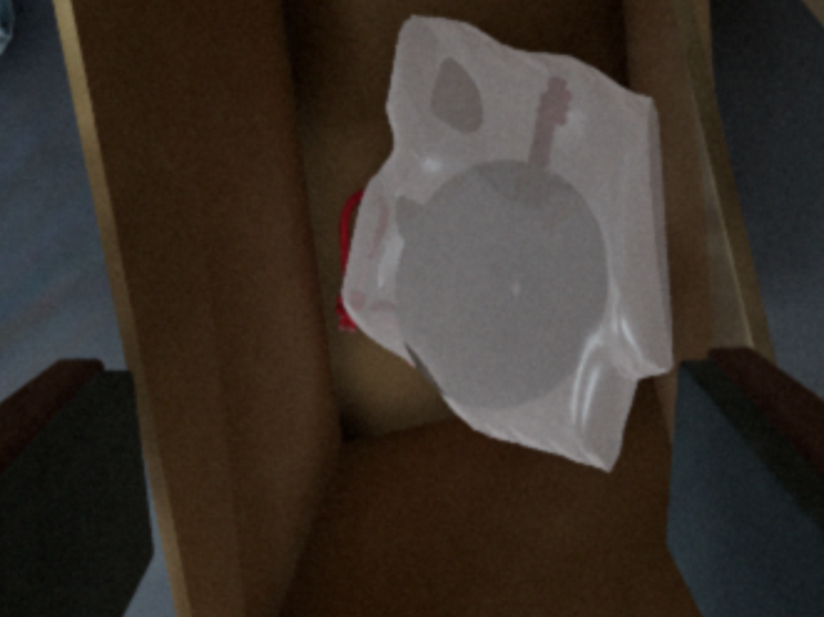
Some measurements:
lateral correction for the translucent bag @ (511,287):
right
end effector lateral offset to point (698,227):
right 4.6 cm
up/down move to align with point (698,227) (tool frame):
up 1.0 cm
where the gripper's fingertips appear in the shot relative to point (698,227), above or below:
below
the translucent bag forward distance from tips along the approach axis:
12.4 cm
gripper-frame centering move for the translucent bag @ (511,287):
right 2.1 cm and down 1.0 cm
